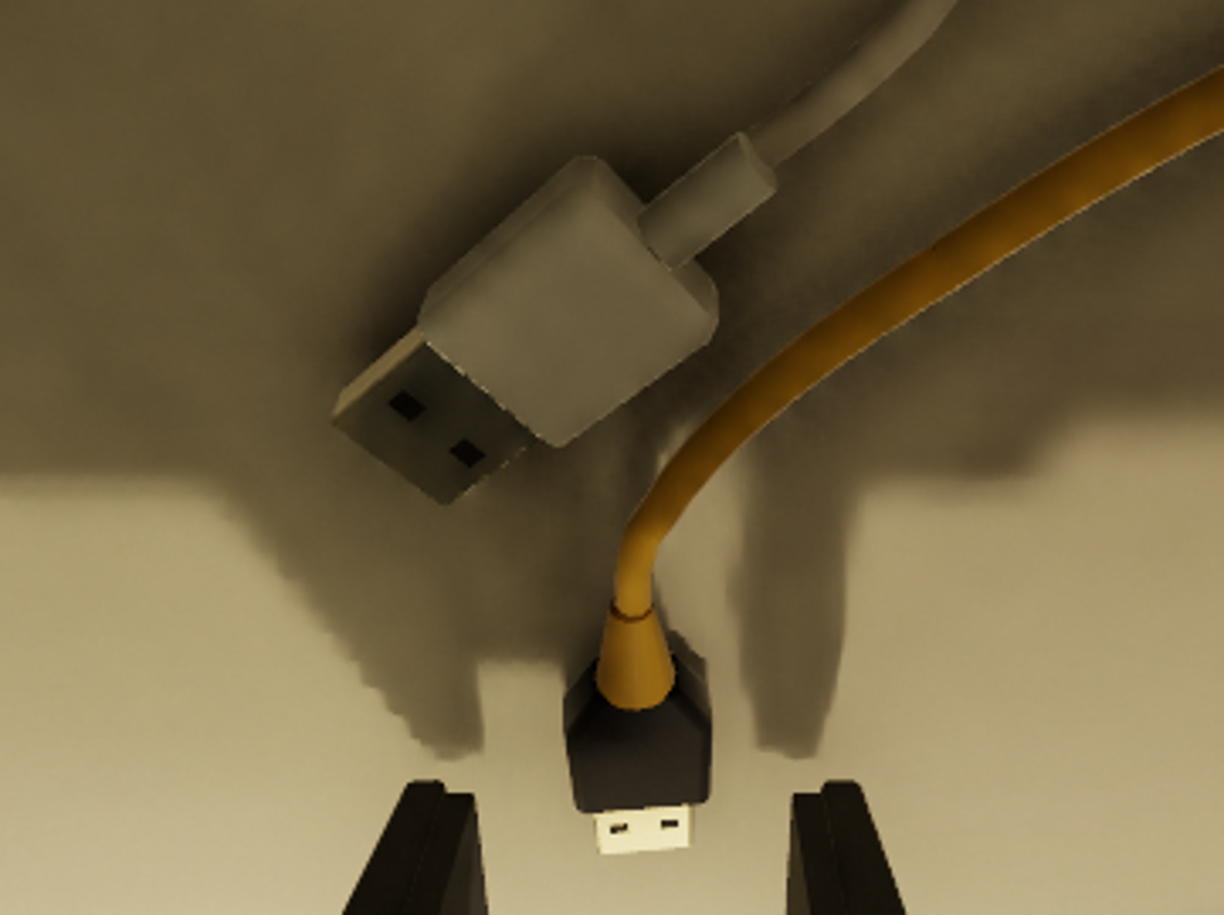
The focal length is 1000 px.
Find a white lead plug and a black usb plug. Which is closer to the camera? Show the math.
White lead plug: pixel (479, 347), depth ≈ 7.1 cm
Black usb plug: pixel (652, 764), depth ≈ 10.8 cm
Comparison: 7.1 < 10.8
Answer: white lead plug
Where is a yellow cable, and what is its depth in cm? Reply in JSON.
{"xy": [1083, 167], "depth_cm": 6.1}
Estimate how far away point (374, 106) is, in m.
0.07
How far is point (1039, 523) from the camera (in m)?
0.09
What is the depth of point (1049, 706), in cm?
11.5
